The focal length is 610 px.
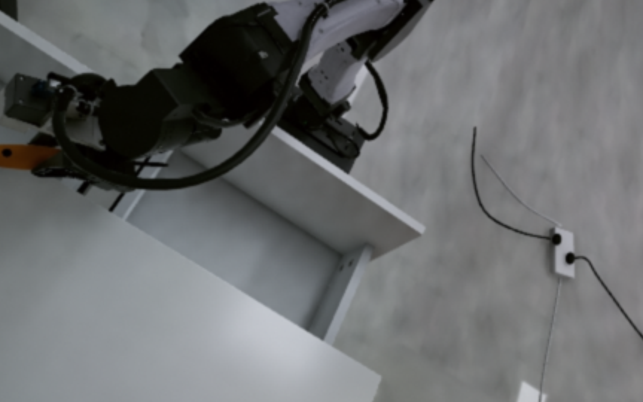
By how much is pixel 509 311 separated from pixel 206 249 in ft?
3.96

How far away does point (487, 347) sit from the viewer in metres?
1.75

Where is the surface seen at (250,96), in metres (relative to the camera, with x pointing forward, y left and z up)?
(0.527, 0.061, 0.091)

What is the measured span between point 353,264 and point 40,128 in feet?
1.73

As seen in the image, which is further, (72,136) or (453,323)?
(453,323)

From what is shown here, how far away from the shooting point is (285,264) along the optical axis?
958mm

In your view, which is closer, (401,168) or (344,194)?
(344,194)

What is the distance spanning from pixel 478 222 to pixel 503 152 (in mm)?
297

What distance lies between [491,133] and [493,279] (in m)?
0.51

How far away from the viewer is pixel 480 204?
1916 millimetres

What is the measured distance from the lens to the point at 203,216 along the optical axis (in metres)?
0.93

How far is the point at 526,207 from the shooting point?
200.1 cm

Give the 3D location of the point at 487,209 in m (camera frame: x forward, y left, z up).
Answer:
(1.928, -0.523, -0.026)

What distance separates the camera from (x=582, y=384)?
1.85m

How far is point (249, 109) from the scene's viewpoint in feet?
1.76

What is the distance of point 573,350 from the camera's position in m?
1.89

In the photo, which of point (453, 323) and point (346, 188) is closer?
point (346, 188)
